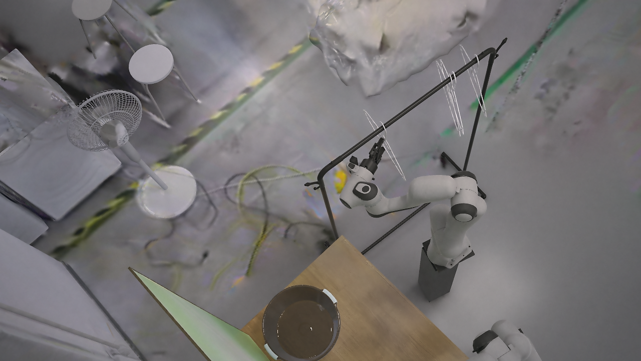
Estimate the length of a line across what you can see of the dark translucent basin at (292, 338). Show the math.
Actual size ~ 37.4 cm
Edge pixels: (262, 322), (340, 322)
Size in the image = 340 - 262 = 78 px
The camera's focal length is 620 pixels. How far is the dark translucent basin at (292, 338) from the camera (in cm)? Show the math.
Depth = focal length * actual size / size in the image = 620 * 37.4 / 78 = 297.3 cm
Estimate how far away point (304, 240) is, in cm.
400.6
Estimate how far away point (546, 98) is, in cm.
421.4
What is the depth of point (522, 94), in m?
4.246
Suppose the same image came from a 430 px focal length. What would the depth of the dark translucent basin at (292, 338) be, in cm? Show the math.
Depth = focal length * actual size / size in the image = 430 * 37.4 / 78 = 206.2 cm
